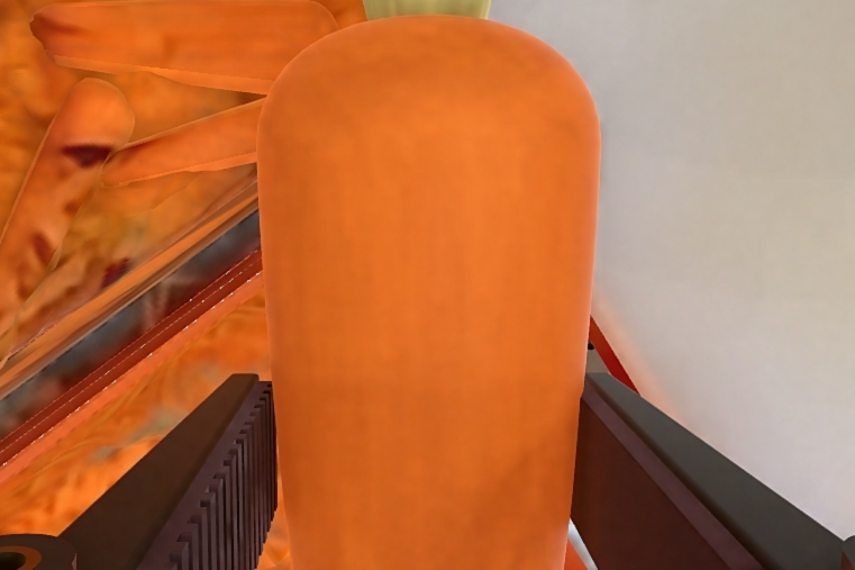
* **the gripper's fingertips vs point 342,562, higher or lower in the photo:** higher
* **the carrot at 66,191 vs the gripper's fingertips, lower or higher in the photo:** higher
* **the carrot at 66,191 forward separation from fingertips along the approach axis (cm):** 25
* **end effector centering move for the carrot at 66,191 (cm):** left 15, then up 4
